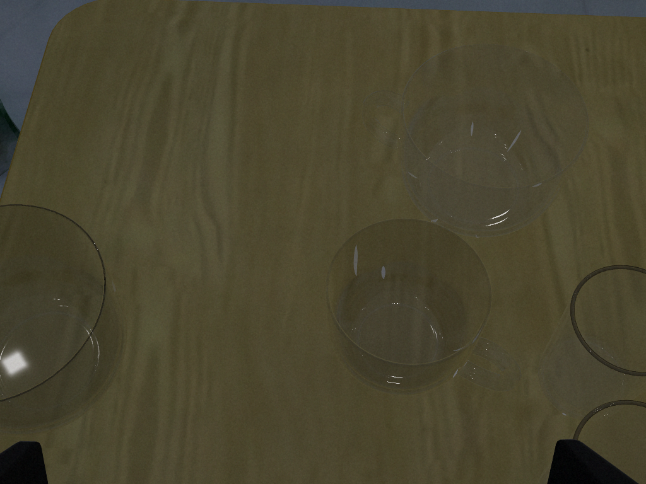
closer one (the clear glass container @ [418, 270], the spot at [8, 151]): clear glass container @ [418, 270]
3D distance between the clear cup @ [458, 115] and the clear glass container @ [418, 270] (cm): 12
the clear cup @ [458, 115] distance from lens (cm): 48
